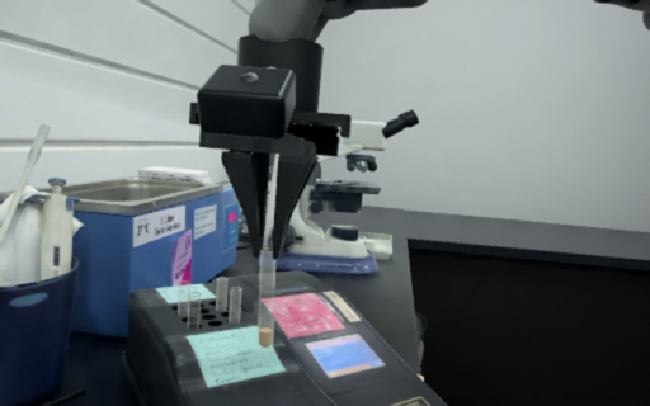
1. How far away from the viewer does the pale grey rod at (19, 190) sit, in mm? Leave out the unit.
521
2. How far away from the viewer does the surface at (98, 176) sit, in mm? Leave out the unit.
1182
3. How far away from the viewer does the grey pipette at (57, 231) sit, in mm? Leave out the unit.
539
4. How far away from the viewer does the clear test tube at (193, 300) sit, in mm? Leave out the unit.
467
